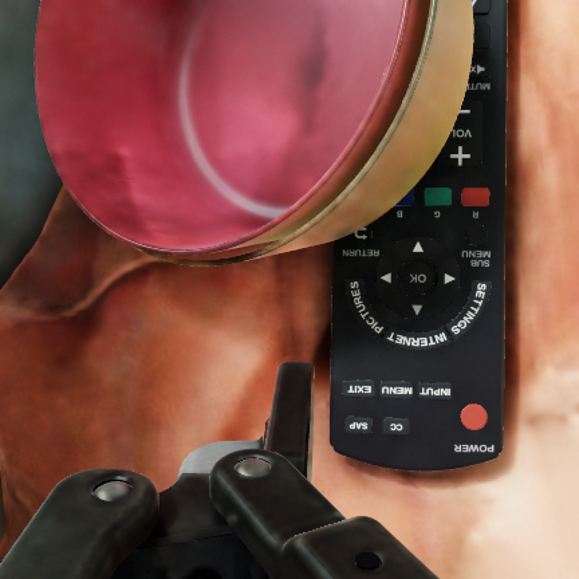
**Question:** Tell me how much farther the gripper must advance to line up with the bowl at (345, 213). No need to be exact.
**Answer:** 4 centimeters

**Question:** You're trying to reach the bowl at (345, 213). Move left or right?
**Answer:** left

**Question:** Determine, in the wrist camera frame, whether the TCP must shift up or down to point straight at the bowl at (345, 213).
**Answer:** up

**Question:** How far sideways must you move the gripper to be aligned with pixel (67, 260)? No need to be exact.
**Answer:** left by 12 centimeters

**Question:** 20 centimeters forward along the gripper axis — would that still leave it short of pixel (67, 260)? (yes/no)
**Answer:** no

